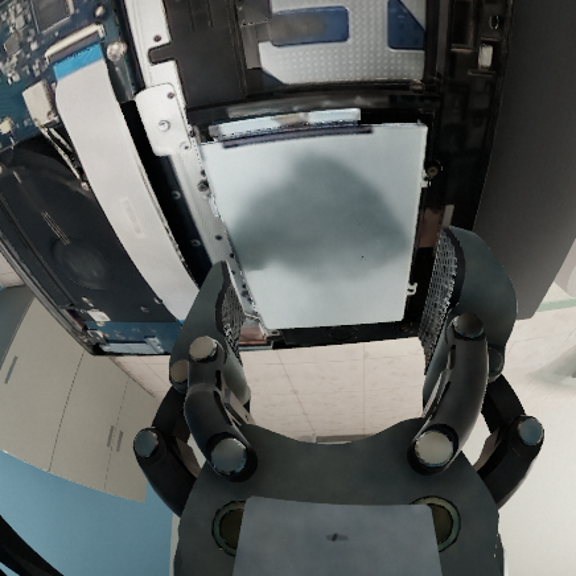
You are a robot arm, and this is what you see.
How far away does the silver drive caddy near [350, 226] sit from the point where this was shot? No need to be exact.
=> 12cm.
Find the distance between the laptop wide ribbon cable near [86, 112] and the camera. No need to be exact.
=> 9cm.
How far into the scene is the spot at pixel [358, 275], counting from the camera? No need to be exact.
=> 14cm.
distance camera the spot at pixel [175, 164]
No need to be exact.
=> 11cm.
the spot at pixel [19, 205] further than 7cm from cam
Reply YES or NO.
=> YES.
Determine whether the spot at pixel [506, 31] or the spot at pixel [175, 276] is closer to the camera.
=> The spot at pixel [506, 31].
